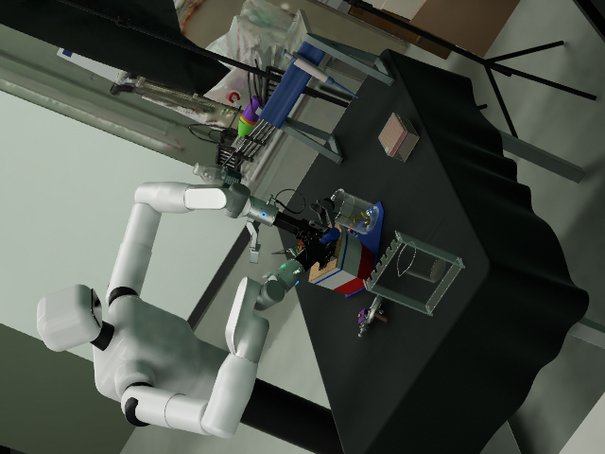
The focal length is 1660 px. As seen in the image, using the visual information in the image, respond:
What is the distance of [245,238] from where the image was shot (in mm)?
6340

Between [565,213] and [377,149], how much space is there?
2.567ft

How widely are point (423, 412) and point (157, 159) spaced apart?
2424 mm

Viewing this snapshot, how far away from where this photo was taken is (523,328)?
3.860 metres

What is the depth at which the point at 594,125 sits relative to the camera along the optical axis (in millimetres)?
5073

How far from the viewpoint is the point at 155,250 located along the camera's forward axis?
6324mm

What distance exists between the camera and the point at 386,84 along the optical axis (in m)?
4.662

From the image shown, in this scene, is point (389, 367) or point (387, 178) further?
point (387, 178)

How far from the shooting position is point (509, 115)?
531.1 cm

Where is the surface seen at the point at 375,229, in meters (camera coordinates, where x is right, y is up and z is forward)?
(0.193, -0.006, 4.367)

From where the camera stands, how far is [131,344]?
4264 mm

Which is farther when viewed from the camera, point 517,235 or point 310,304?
point 310,304

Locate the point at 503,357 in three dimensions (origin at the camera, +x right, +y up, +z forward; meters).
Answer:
(0.472, -0.306, 3.904)

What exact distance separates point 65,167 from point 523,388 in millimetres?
2617

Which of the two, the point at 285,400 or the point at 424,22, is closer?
the point at 285,400

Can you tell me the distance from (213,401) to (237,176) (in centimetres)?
171.2

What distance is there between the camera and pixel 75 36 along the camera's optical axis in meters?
5.180
